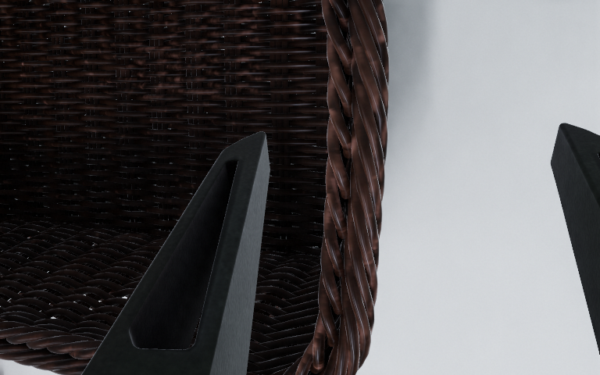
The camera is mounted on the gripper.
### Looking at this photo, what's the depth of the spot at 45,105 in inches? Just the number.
13.4

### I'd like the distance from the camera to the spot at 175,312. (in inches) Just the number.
3.8

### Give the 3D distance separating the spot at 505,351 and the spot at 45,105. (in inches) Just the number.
10.0

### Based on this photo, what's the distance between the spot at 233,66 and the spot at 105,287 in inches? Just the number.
4.4

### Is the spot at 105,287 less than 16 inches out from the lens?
Yes.

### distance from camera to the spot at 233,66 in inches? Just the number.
11.4

